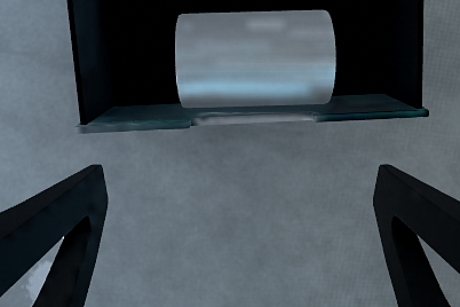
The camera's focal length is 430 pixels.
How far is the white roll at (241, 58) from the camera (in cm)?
15.9
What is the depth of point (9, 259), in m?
0.074
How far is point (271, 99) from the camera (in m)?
0.168
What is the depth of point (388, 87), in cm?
19.1
